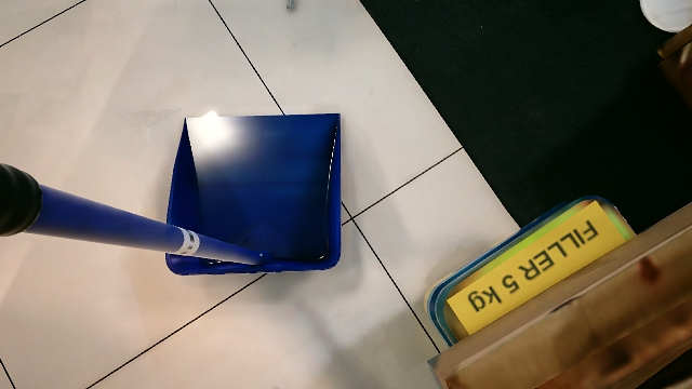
Which is closer: the yellow container near <457, 304>, the blue dustpan? Format: JSON
Answer:
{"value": "yellow container"}
How long is it, the yellow container near <457, 304>? (in mm) Format: JSON
Answer:
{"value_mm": 252}
Length of the straight line joining the yellow container near <457, 304> and the blue dustpan near <290, 182>? (in mm) Format: JSON
Answer:
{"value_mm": 394}
